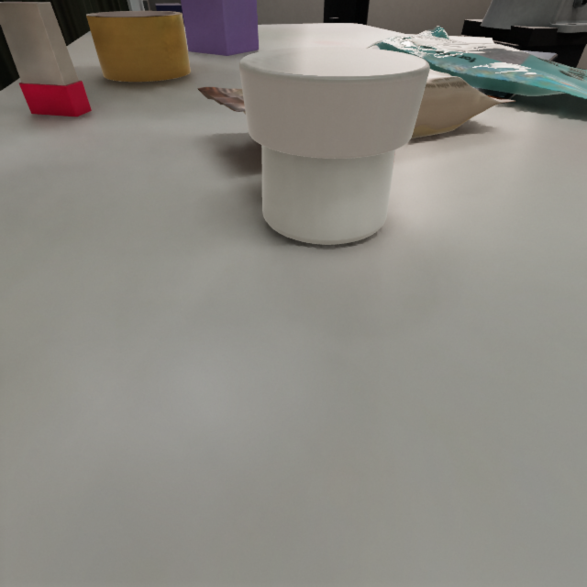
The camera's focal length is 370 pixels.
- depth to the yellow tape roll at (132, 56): 340 millimetres.
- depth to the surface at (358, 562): 62 millimetres.
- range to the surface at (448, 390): 88 millimetres.
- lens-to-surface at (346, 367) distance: 94 millimetres.
